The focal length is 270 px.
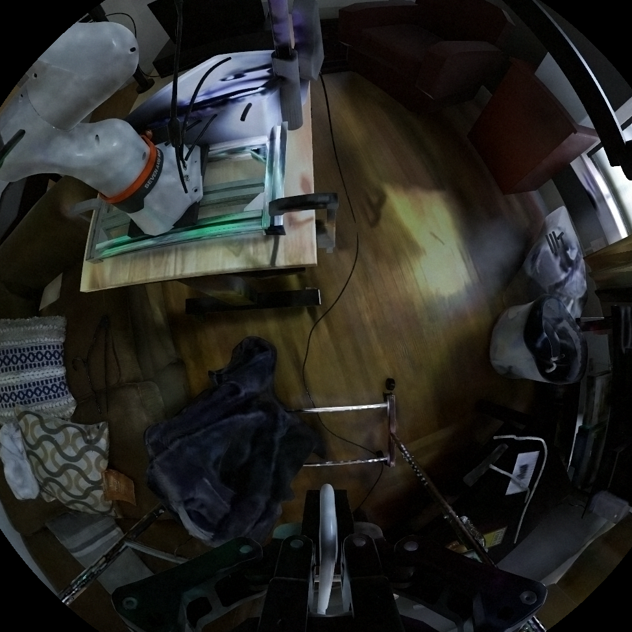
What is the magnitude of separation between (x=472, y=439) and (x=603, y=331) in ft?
3.13

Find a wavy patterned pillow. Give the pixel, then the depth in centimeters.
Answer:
[80, 455], 58.0 centimeters

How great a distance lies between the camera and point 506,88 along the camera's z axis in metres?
0.77

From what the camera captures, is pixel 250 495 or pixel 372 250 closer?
pixel 250 495

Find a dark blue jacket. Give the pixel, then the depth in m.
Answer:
[219, 490], 0.507 m

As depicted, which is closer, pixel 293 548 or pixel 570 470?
pixel 293 548

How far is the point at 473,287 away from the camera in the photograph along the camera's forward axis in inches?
46.59

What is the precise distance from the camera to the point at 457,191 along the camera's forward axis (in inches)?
48.94

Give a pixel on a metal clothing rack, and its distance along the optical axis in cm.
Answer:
[140,526], 36.1 cm

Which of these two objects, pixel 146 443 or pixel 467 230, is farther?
pixel 467 230

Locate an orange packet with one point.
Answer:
[120, 486]

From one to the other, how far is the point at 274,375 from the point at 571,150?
6.348 ft

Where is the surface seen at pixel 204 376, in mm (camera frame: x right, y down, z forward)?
(-551, 297, 1203)

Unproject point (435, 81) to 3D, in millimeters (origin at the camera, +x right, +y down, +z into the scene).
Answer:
(628, -1258, 919)

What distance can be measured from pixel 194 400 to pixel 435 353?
1.04m

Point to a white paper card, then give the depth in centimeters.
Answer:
(522, 462), 67.3 centimeters

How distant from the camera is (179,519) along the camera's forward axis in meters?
0.40

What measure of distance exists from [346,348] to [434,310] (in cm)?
46.2

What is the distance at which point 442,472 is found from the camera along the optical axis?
3.617 feet

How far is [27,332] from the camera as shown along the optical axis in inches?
23.70

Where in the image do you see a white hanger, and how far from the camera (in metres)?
[328,519], 0.083 metres

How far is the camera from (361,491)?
1118 mm

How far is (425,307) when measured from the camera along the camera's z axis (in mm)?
1183
